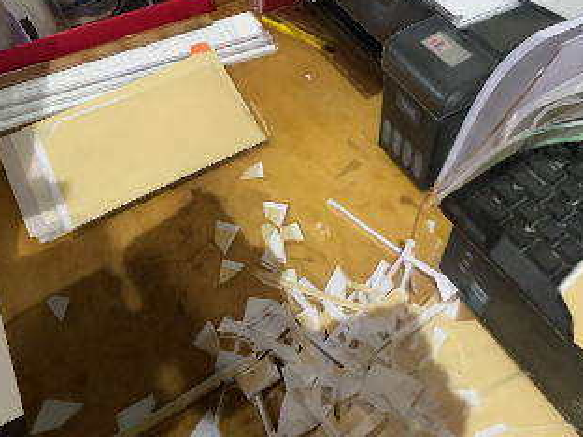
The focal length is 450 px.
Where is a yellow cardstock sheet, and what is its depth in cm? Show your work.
Location: (77, 174)
Edge pixels: (47, 181), (240, 104)
Size in pixels = sqrt((240 - 47)^2 + (181 - 104)^2) = 208 px
Physical size ≈ 21.4 cm
Depth = focal length * physical size / size in pixels = 450 * 21.4 / 208 = 46.3 cm
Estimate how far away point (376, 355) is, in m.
0.362
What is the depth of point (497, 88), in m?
0.323
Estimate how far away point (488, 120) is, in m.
0.373
